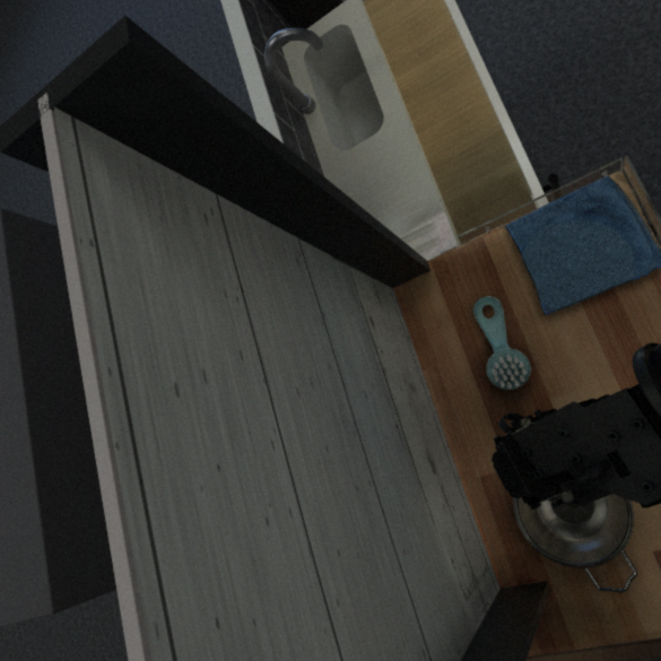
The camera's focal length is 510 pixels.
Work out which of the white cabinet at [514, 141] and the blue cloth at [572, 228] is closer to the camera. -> the blue cloth
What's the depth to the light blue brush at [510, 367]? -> The light blue brush at [510, 367] sits about 49.9 cm away.
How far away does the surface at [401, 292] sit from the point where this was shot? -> Roughly 57.8 cm from the viewpoint.
